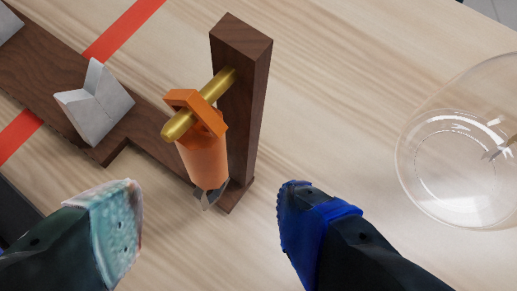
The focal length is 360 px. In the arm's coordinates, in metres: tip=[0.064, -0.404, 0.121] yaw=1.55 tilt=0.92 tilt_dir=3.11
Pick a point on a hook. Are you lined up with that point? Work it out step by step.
Hook: at (204, 140)
Spot straight below the gripper: (224, 234)
Offset right in the image ≈ -0.002 m
Offset up in the image ≈ 0.014 m
Image right, in the arm's axes = (cos(yaw), sin(yaw)) = (cos(1.55), sin(1.55)) = (0.021, 1.000)
Image up, in the arm's axes = (-sin(yaw), cos(yaw)) = (-1.000, 0.021)
Move = offset right × image right + offset up × image up = -0.002 × (0.021, 1.000) + 0.014 × (-1.000, 0.021) = (-0.014, -0.002) m
Target = tip + move = (0.064, -0.404) + (-0.014, -0.002) = (0.050, -0.406) m
Length of the move = √((-0.014)² + (-0.002)²) = 0.014 m
Lined up (within 0.02 m)? 0.014 < 0.02, so yes
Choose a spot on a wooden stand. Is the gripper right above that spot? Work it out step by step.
Wooden stand: at (78, 117)
Spot straight below the gripper: (224, 234)
Offset right in the image ≈ -0.085 m
Offset up in the image ≈ 0.065 m
Image right, in the arm's axes = (cos(yaw), sin(yaw)) = (cos(1.55), sin(1.55)) = (0.021, 1.000)
Image up, in the arm's axes = (-sin(yaw), cos(yaw)) = (-1.000, 0.021)
Move = offset right × image right + offset up × image up = -0.085 × (0.021, 1.000) + 0.065 × (-1.000, 0.021) = (-0.067, -0.084) m
Target = tip + move = (0.064, -0.404) + (-0.067, -0.084) = (-0.003, -0.488) m
Length of the move = √((-0.067)² + (-0.084)²) = 0.107 m
Lined up (within 0.02 m)? 0.107 ≥ 0.02, so no
